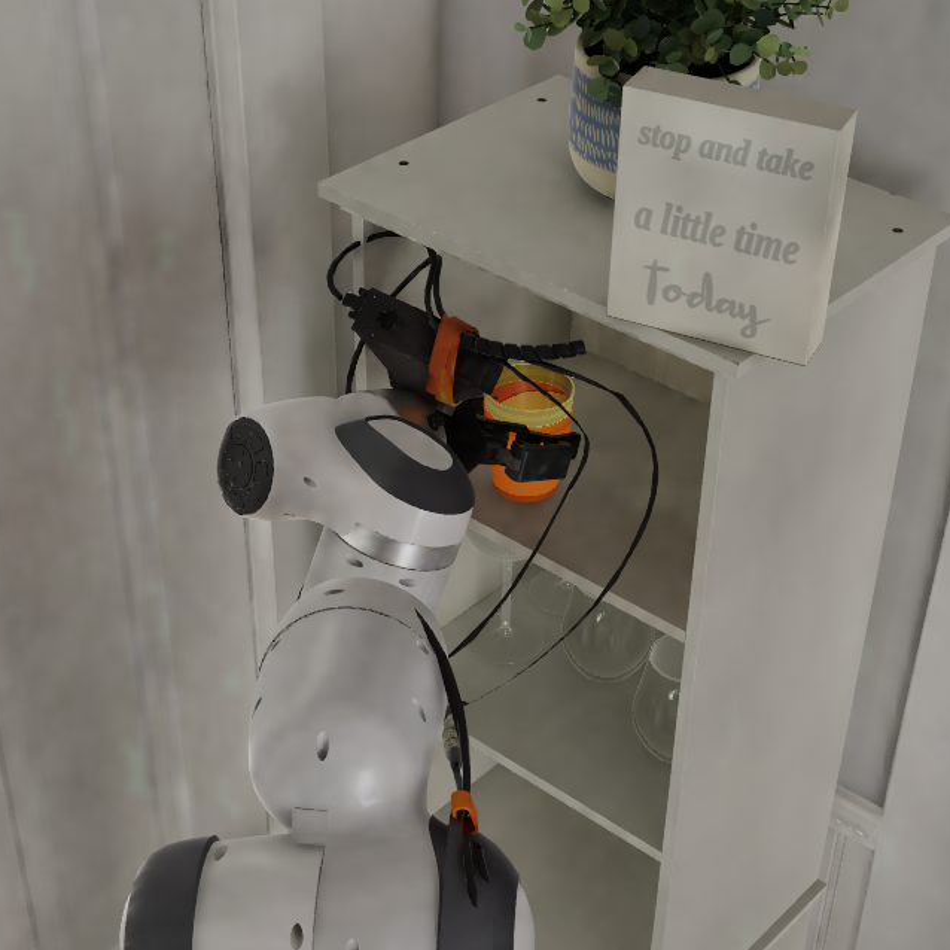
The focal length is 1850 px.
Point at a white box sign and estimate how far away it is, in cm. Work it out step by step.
Pixel: (740, 154)
Edges: (703, 340), (742, 86)
Size in the image = sqrt((742 - 703)^2 + (340 - 86)^2) = 257 px
Physical size: about 17.7 cm
Depth = focal length * physical size / size in the image = 1850 * 17.7 / 257 = 127.4 cm
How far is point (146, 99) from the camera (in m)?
1.51
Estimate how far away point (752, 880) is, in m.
1.76
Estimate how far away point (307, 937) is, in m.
0.94
